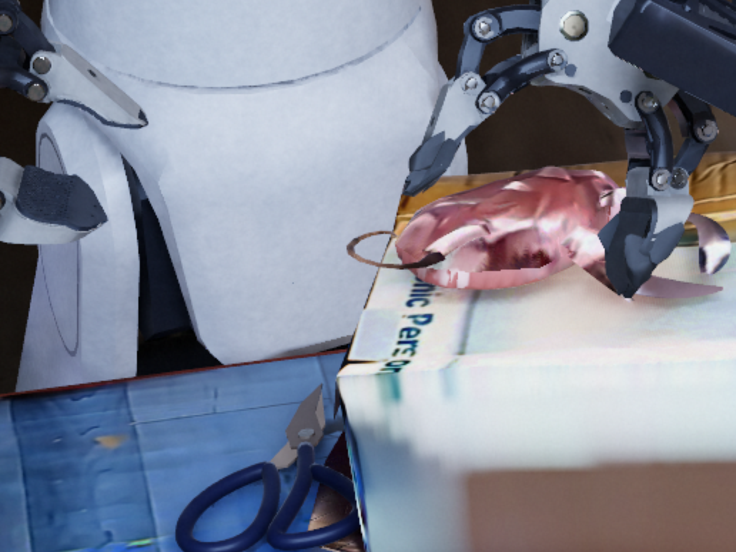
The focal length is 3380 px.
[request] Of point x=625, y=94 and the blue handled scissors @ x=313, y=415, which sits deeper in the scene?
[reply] the blue handled scissors @ x=313, y=415
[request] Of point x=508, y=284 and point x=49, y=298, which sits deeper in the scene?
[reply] point x=49, y=298
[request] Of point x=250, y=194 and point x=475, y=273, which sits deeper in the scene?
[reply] point x=250, y=194
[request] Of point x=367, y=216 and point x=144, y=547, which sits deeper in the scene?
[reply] point x=367, y=216
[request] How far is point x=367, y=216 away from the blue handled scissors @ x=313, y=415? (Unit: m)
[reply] roughly 0.26 m
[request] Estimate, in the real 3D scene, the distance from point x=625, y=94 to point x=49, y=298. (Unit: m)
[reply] approx 0.79 m
